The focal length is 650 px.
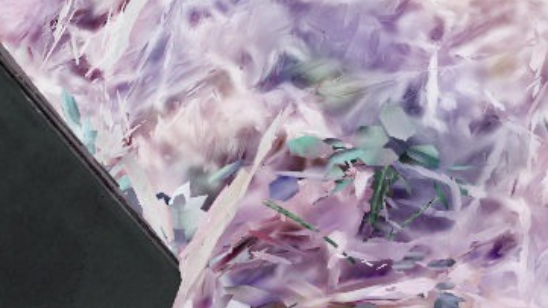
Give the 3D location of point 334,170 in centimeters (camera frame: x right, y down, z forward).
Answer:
(1.9, 0.5, 20.5)

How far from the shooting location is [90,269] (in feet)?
0.28

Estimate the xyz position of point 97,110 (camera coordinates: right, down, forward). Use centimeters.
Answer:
(-7.6, -1.9, 27.6)

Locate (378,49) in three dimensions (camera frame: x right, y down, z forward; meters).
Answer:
(0.041, -0.041, 0.263)

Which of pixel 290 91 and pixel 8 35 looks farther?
pixel 8 35

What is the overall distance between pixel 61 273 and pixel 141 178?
0.08m

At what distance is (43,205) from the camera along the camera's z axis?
0.08 meters

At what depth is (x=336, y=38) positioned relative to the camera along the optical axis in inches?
9.80

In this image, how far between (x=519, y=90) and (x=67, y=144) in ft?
0.61

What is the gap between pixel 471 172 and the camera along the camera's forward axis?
0.702ft

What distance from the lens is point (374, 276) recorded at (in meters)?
0.20

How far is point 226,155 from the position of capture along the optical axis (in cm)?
24.6

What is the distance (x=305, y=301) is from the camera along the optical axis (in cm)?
20.0

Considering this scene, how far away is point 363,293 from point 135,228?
13.2 centimetres

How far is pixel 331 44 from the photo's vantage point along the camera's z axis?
253 mm

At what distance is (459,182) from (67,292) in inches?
6.01

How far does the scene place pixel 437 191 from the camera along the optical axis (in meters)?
0.21

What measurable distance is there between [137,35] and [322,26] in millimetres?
94

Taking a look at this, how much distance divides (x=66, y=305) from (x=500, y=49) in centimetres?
19.6
